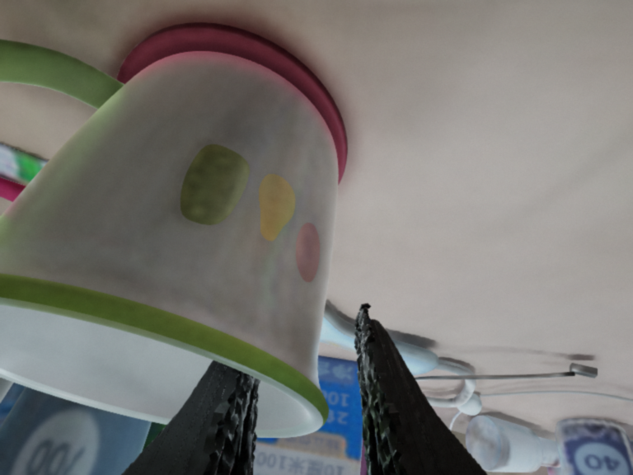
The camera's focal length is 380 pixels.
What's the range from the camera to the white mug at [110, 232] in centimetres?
about 6.9 cm

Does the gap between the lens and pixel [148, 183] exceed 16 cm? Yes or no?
no

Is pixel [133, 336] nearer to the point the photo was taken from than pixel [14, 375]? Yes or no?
no

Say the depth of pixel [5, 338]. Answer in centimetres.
about 10.5 cm

